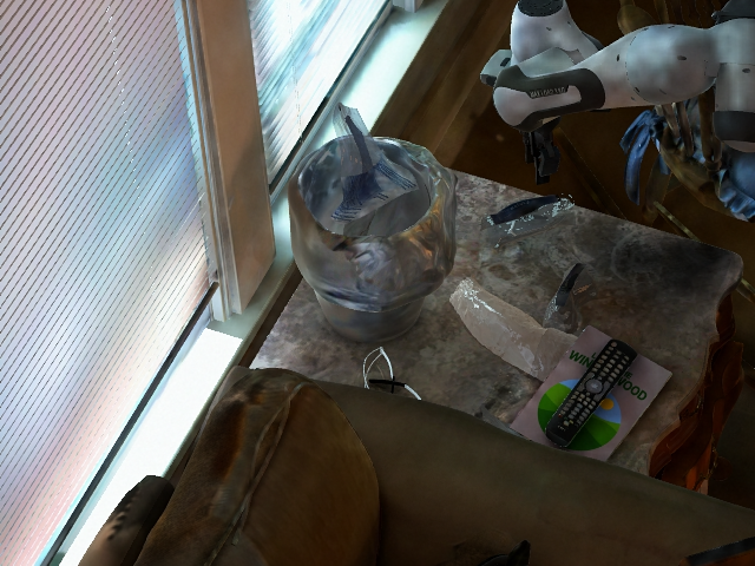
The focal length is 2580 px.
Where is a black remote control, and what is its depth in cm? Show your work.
Position in the image: (598, 376)
Edge pixels: (577, 383), (602, 402)
Size in the image = sqrt((602 - 577)**2 + (402 - 383)**2) = 31 px
True size ~ 4.8 cm
Distance from the camera = focal length * true size / size in the image = 2580 * 4.8 / 31 = 399.5 cm
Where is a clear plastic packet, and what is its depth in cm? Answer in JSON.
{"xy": [576, 288], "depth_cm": 407.1}
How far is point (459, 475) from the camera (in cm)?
370.0
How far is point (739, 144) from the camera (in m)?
3.47
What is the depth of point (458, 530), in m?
3.67
